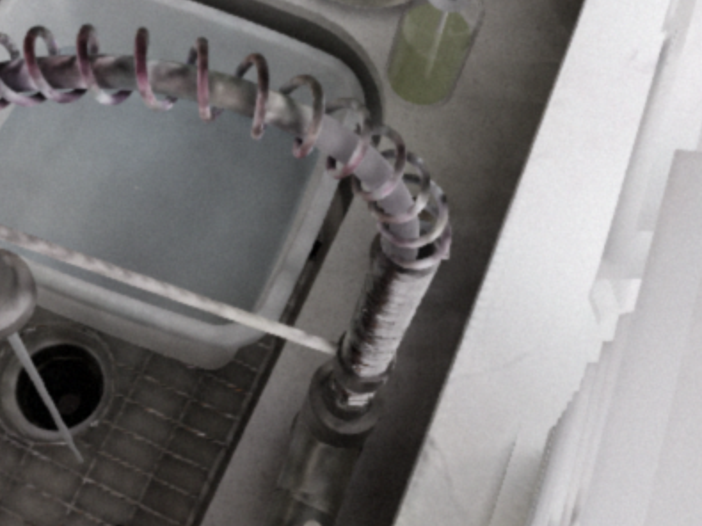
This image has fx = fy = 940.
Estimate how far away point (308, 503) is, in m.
0.583
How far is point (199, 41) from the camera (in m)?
0.306
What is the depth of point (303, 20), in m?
0.904
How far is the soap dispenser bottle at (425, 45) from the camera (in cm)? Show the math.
Actual size ≈ 6.2 cm
Opposite edges: (394, 35), (466, 59)
Size in the image = sqrt((466 - 394)^2 + (59 - 35)^2) = 76 px
Distance from the camera = focal length * actual size / size in the image = 940 * 6.2 / 76 = 76.7 cm
